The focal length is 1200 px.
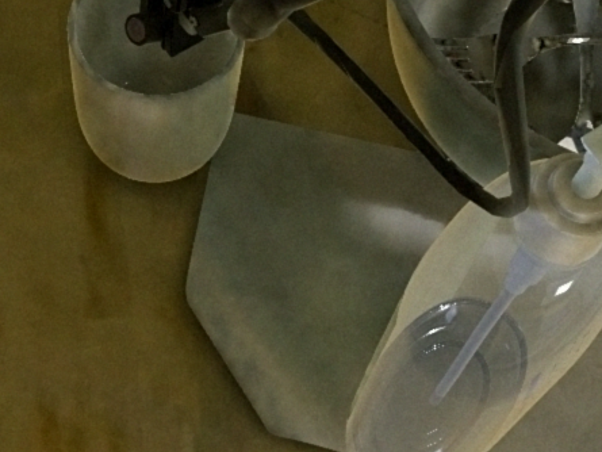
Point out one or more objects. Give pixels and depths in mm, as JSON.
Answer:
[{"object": "clear pump bottle", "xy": [470, 363], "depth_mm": 414}]

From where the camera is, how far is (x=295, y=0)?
0.969 feet

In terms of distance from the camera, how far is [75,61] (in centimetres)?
54.3

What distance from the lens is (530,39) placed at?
63.3 centimetres

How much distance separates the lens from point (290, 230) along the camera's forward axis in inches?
24.56

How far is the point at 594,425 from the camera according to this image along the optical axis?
59.8cm

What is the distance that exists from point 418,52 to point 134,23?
12.8 centimetres

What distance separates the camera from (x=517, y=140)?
0.979ft

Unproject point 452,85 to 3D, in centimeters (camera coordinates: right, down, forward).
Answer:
(6.4, -5.9, 51.2)

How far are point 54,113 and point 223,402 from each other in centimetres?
18.3

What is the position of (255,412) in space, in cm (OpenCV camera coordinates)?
(-2.2, 8.9, 58.2)

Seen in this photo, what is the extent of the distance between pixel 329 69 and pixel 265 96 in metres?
0.04

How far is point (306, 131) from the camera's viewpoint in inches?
25.59

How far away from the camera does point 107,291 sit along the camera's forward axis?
1.966ft
